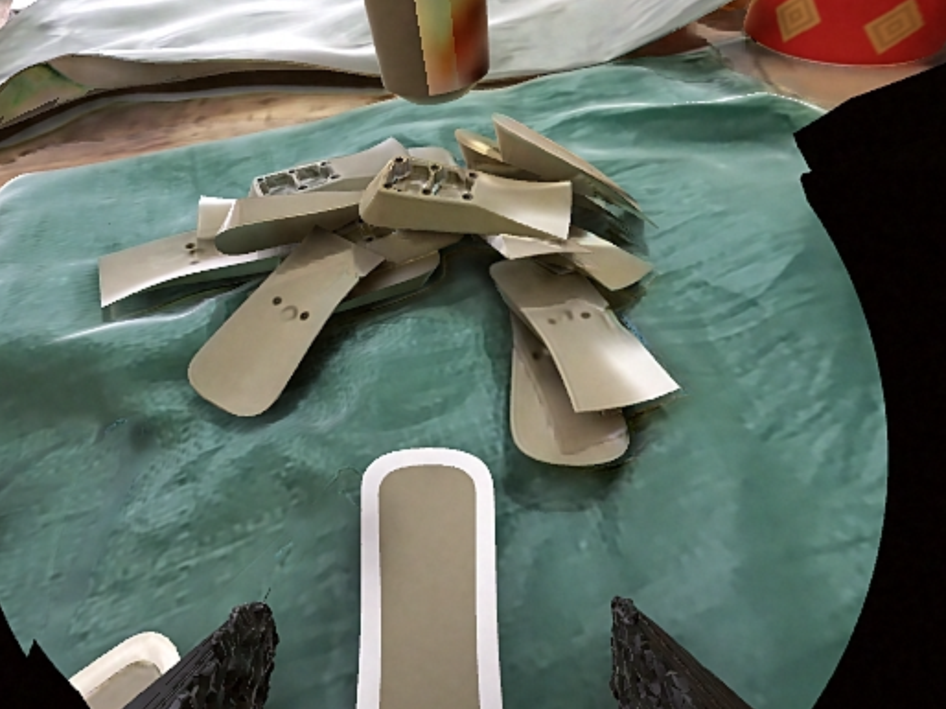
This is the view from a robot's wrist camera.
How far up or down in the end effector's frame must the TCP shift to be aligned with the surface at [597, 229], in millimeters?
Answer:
65 mm up
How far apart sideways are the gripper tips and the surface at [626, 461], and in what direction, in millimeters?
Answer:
77 mm to the right
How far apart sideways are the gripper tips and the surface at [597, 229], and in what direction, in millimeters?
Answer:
98 mm to the right
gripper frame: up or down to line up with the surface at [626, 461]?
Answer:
down
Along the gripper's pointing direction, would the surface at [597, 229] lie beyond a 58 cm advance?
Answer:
no
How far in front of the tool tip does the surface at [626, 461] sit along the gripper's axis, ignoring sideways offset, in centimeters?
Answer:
9.5 cm
